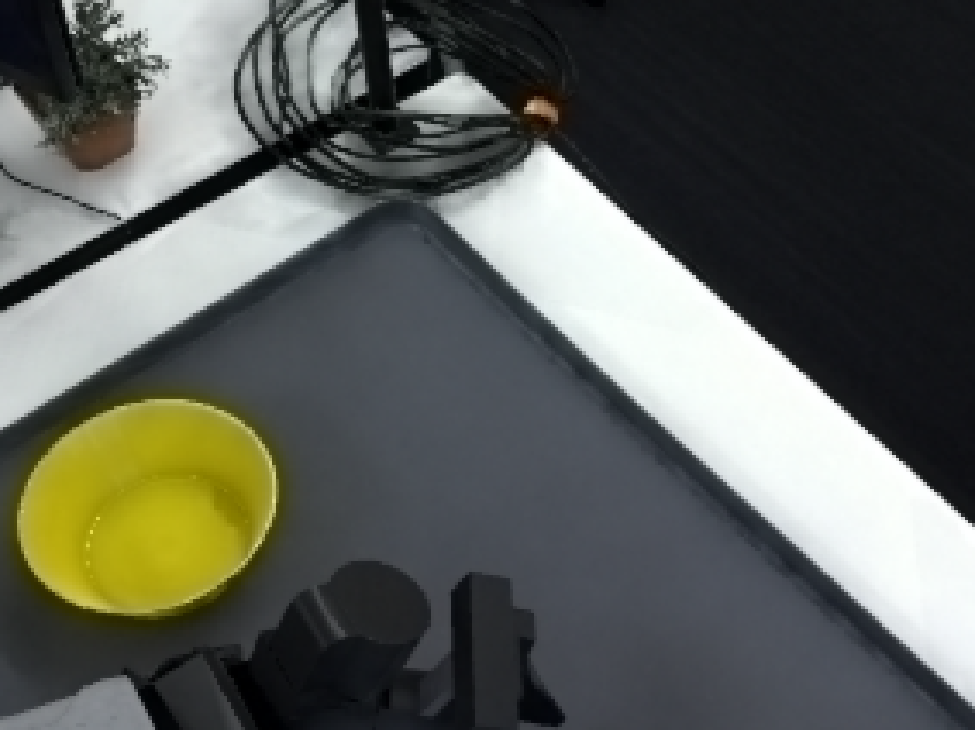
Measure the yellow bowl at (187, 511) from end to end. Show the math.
True span: about 17.5 cm
Endpoints: (20, 507), (274, 507)
Span in pixels = 274 - 20 = 254 px
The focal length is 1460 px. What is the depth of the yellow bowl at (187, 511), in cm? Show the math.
Distance from the camera = focal length * true span / span in pixels = 1460 * 17.5 / 254 = 100.6 cm
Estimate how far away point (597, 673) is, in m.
1.054
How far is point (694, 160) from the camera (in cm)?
238.5
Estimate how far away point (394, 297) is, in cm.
123.9
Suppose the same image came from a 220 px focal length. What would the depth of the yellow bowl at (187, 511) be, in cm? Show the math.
Distance from the camera = focal length * true span / span in pixels = 220 * 17.5 / 254 = 15.2 cm
